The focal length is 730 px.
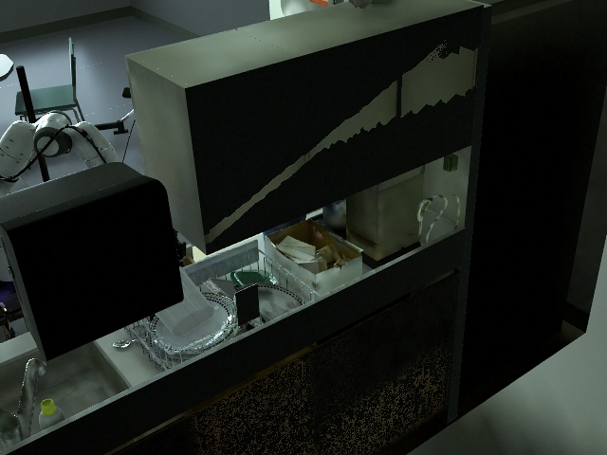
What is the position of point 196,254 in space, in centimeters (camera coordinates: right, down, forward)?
(-63.3, 16.0, 433.4)

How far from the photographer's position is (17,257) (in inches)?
62.75

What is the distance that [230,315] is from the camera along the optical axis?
2289 millimetres

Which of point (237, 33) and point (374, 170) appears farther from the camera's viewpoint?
point (374, 170)

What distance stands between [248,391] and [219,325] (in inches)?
8.73

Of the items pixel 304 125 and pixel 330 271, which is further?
pixel 330 271

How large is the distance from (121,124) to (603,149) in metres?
2.037

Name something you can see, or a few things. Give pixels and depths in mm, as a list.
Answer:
- faucet (29,380): 1997 mm

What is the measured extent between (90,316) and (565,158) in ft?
6.641

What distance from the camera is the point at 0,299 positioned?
104.46 inches

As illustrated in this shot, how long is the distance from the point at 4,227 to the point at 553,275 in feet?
8.069

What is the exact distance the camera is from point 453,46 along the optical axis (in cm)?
217.4

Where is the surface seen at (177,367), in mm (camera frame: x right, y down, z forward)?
(-348, 387, 2021)

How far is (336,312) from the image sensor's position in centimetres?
232.7

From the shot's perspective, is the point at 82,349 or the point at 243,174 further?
the point at 82,349

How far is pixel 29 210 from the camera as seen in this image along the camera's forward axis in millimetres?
1664

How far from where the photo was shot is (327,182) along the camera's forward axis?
6.829ft

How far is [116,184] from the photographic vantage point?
175.7 centimetres
